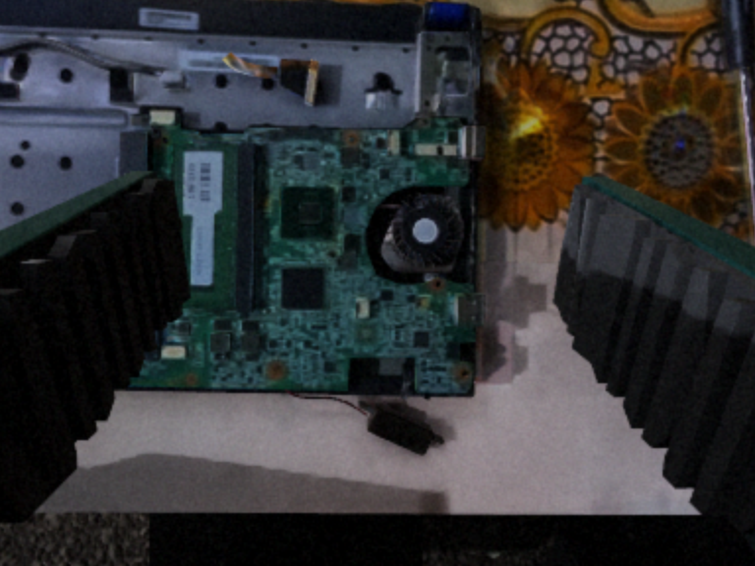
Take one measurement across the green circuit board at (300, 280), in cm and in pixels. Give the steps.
Actual span ≈ 11.4 cm
Edges: (298, 390), (305, 128)
Apparent span = √((305 − 298)² + (390 − 128)²) = 262 px
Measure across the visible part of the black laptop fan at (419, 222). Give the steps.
Actual span ≈ 3.6 cm
Edges: (419, 192), (419, 273)
Apparent span = 273 − 192 = 81 px
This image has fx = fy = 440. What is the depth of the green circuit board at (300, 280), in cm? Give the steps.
Depth = focal length × actual span / apparent span = 440 × 11.4 / 262 = 19.1 cm
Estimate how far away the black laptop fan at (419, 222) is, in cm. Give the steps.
Depth = focal length × actual span / apparent span = 440 × 3.6 / 81 = 19.6 cm
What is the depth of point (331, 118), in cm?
19.6
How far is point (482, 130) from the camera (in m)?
0.188
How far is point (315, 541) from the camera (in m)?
0.634
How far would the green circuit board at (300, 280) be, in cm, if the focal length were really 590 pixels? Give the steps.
Depth = focal length × actual span / apparent span = 590 × 11.4 / 262 = 25.7 cm
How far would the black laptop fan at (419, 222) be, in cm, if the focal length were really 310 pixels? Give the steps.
Depth = focal length × actual span / apparent span = 310 × 3.6 / 81 = 13.8 cm
